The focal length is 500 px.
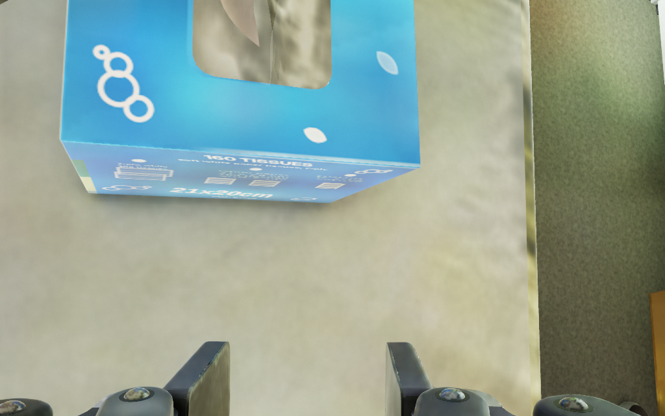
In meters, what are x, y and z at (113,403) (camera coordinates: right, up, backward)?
(-0.036, -0.032, -0.083)

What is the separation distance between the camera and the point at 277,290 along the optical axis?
254 millimetres

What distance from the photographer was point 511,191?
0.317m

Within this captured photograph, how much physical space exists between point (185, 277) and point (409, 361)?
0.154 metres

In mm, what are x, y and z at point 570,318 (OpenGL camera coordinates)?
(615, -286, -1296)

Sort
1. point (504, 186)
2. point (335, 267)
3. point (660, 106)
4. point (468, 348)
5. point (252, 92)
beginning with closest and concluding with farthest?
point (252, 92)
point (335, 267)
point (468, 348)
point (504, 186)
point (660, 106)

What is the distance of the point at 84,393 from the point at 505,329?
0.228m

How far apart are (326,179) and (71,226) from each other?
11.8cm

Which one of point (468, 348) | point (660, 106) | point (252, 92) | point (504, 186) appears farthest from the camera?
point (660, 106)

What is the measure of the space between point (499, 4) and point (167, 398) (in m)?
0.331

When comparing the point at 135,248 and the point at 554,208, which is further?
the point at 554,208

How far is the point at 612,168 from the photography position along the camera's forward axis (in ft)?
4.672

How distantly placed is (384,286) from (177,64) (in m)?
0.167

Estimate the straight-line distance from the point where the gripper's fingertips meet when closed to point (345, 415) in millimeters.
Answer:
141

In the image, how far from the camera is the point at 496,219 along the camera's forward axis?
1.018 ft

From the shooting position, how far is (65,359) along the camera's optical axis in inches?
8.51

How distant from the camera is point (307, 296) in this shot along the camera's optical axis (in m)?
0.259

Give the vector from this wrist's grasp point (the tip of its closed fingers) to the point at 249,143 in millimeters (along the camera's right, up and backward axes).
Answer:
(-20, 67, -30)

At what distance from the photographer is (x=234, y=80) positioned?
163 millimetres

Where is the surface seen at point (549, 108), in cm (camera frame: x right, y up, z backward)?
(59.2, 27.2, -136.6)

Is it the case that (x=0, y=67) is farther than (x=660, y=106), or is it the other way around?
(x=660, y=106)

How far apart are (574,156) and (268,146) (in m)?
1.397

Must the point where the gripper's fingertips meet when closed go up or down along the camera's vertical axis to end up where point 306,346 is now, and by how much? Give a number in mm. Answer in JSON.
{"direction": "down", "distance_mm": 25}

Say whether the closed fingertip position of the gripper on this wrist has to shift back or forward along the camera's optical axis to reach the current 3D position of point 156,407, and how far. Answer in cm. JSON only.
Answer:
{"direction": "back", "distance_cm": 5.1}

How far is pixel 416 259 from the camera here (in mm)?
286

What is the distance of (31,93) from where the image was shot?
225 millimetres

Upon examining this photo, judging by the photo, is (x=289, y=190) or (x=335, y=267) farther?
(x=335, y=267)
